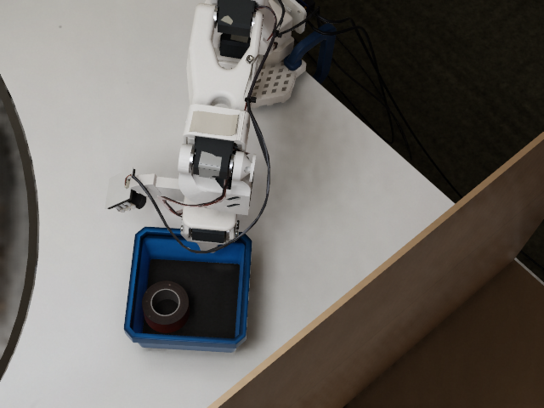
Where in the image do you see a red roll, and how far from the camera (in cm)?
(167, 325), 110.0 cm

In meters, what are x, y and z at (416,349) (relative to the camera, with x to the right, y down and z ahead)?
(0.141, 0.142, 1.133)

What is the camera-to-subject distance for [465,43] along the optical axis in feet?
7.230

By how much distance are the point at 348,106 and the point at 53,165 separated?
1003 millimetres

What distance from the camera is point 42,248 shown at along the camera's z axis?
1.158 metres

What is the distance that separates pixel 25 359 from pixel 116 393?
9.4 cm

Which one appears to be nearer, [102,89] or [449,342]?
[449,342]

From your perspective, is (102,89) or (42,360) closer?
(42,360)

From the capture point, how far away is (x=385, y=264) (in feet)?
2.269

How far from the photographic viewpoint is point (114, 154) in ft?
3.972

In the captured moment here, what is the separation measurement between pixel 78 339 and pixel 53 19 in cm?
37.5

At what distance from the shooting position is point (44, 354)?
1.109 metres

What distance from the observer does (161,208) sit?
1186 mm

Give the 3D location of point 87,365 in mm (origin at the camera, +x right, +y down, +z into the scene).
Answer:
(-175, 153, 1108)

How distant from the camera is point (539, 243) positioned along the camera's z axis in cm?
202.6

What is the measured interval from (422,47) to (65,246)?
3.913 ft

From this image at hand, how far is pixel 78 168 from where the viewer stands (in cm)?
120.0

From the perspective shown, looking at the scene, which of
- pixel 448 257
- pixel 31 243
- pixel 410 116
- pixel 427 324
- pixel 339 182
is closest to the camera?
pixel 31 243
